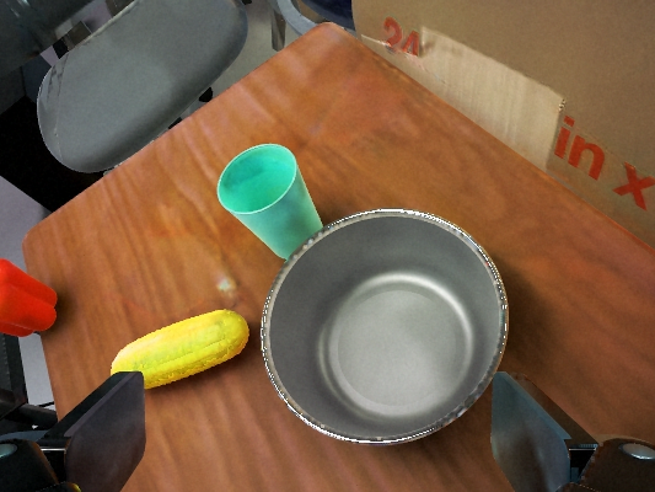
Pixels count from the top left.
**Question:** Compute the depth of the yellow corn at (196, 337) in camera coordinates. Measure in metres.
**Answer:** 0.279 metres

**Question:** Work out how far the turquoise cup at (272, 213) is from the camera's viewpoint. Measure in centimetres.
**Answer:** 26.9 centimetres

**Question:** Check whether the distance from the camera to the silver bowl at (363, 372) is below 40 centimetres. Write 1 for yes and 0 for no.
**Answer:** 1

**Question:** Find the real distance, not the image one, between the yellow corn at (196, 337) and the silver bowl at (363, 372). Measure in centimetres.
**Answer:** 9.8 centimetres

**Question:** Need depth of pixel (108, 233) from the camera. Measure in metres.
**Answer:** 0.396 metres

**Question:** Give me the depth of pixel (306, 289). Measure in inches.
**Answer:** 10.9 inches

